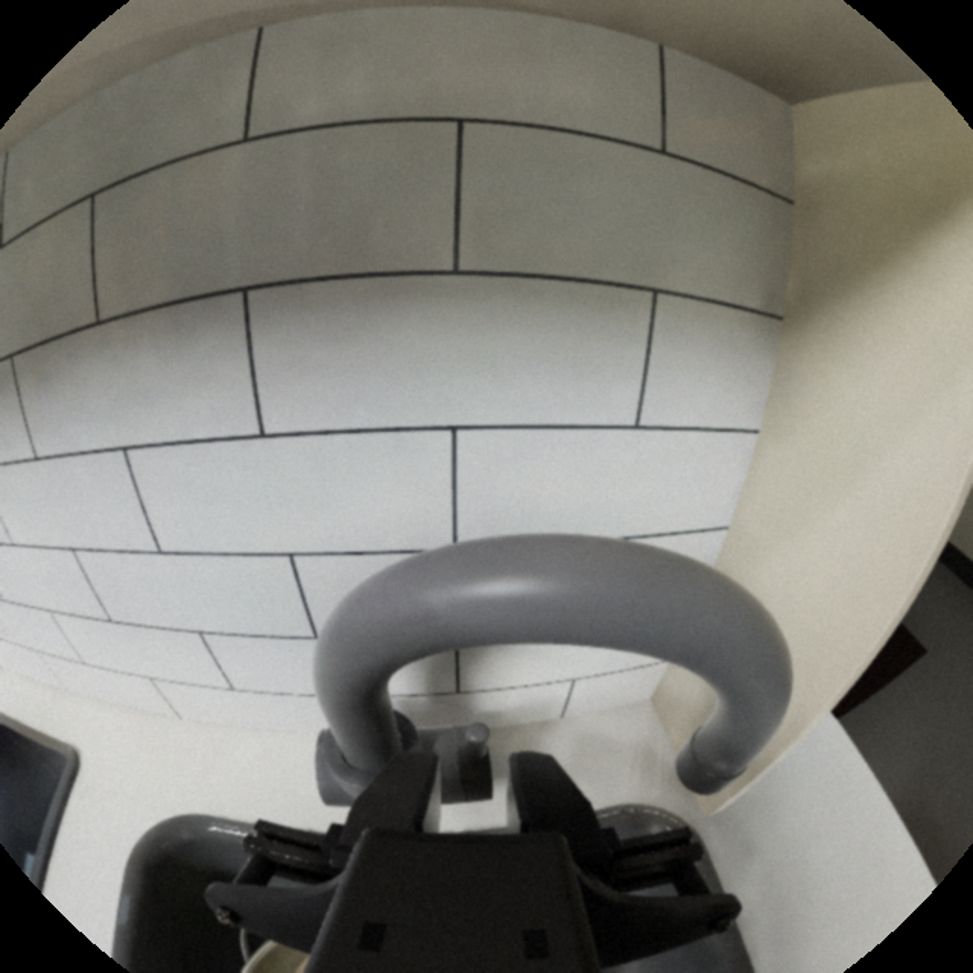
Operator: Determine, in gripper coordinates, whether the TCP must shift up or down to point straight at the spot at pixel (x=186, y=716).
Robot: down
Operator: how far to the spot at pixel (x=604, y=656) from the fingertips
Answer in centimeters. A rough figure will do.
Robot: 8 centimeters
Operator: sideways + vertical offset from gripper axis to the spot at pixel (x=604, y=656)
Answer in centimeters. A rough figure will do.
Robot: 5 centimeters right / 2 centimeters up
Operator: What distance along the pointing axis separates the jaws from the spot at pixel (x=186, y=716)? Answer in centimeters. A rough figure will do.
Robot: 5 centimeters
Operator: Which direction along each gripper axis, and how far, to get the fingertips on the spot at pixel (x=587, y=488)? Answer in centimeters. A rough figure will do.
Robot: 3 centimeters right / 9 centimeters up / 1 centimeter forward
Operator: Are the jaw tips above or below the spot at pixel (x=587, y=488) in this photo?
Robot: below
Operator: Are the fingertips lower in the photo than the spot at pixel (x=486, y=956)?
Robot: no
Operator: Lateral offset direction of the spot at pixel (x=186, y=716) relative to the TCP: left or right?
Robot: left
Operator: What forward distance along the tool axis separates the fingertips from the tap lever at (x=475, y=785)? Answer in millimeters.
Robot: 17 millimeters
